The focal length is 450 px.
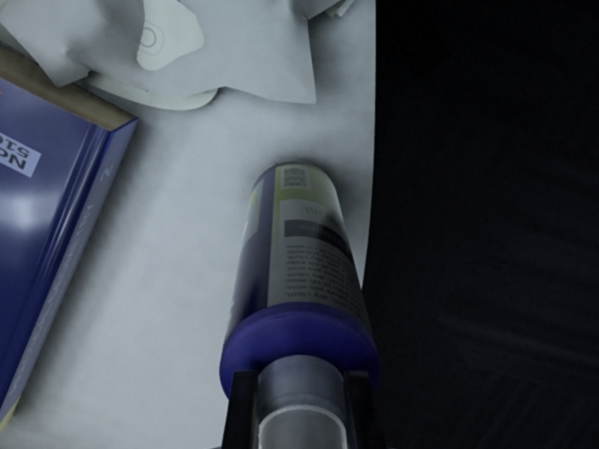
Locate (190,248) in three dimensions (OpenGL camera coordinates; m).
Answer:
(-0.068, -0.015, -0.277)

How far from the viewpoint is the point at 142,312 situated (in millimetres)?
293

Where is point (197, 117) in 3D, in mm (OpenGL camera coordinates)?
(-56, 59, -248)

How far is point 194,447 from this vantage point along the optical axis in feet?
1.114

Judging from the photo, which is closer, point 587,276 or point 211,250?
point 211,250

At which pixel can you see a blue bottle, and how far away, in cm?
(272, 308), 13.5 cm

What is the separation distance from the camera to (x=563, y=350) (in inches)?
49.00

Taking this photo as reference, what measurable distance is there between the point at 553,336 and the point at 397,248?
0.515 metres

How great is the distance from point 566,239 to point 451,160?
1.198 ft

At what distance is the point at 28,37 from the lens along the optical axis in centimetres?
20.9

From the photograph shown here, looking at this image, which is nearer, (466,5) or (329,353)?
(329,353)

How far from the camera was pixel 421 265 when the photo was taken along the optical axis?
3.668ft

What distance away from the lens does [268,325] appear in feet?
0.434

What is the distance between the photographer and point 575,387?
1297 mm

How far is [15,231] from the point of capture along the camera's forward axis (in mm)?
221

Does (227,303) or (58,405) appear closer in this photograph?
(227,303)

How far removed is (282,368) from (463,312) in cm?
114.7

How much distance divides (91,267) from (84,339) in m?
0.055
